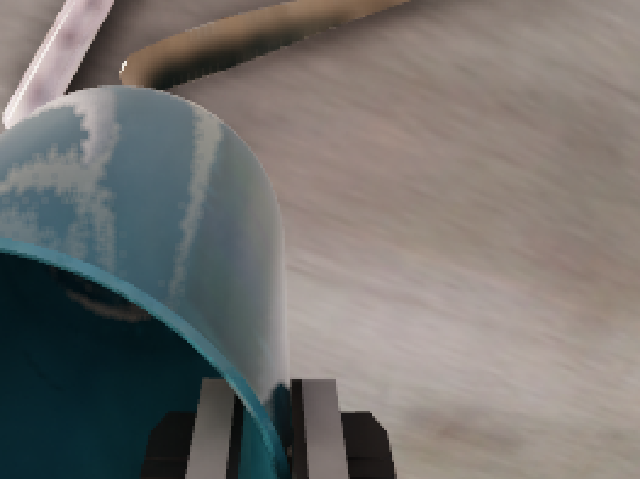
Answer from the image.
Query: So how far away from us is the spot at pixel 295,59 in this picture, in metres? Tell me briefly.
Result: 0.220m from the camera.
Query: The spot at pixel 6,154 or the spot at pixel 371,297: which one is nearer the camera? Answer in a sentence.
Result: The spot at pixel 6,154 is the nearer one.
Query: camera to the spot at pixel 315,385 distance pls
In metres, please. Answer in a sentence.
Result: Its depth is about 0.112m.
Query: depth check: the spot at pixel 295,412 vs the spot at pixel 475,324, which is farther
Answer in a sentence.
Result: The spot at pixel 475,324 is more distant.
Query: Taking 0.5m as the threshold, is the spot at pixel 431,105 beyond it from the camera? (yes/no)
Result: no
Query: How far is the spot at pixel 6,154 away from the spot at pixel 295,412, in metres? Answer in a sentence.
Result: They're about 0.060m apart.
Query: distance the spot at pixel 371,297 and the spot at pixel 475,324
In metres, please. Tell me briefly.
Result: Around 0.037m, point to point.
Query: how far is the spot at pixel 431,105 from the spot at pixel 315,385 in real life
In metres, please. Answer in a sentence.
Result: My estimate is 0.134m.
